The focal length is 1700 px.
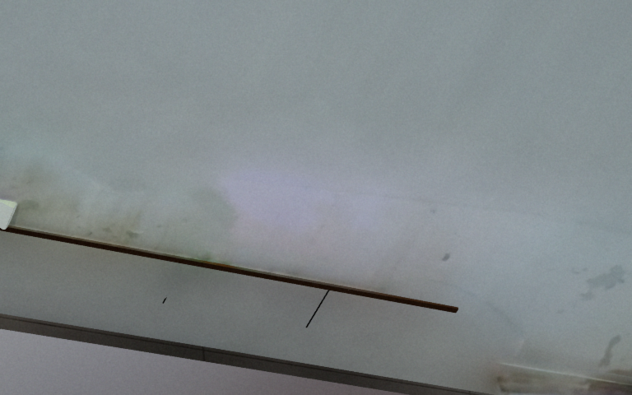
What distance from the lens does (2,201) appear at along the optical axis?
4.003 meters

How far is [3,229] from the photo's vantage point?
4048 millimetres

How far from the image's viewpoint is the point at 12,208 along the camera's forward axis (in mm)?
4003

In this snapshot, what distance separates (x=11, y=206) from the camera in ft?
13.132

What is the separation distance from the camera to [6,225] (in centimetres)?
403.8

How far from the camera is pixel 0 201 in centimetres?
400.1
